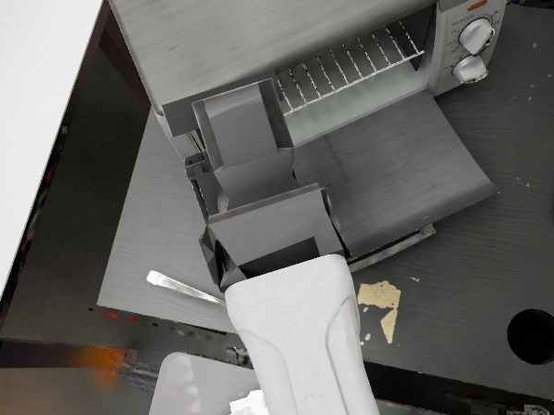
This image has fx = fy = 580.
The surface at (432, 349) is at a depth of 67 centimetres.
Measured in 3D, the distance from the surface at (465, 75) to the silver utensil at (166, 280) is 43 centimetres.
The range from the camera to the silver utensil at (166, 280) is 72 centimetres.
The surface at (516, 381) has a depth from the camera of 66 centimetres.
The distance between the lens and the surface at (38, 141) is 83 centimetres.
